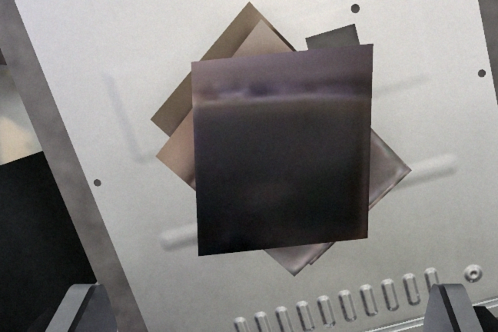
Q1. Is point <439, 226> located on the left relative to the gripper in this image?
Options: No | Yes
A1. No

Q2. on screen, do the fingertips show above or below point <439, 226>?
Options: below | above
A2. below

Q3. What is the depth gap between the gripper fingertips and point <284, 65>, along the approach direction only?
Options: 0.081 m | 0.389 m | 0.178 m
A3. 0.081 m

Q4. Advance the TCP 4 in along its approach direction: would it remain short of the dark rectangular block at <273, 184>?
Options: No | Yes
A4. No

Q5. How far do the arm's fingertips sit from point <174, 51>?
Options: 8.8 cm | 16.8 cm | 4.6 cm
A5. 16.8 cm

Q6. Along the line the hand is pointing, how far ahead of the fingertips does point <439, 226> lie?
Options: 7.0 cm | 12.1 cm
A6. 12.1 cm

